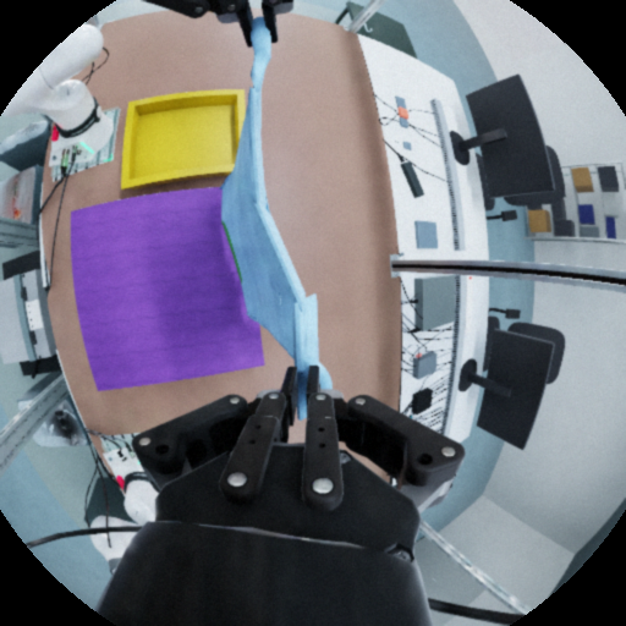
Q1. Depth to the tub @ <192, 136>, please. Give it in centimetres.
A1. Roughly 55.6 centimeters from the viewpoint.

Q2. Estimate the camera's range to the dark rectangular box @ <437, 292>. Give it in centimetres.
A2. Roughly 95.4 centimeters from the viewpoint.

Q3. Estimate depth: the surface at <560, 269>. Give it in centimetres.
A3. Looks like 34.3 centimeters.

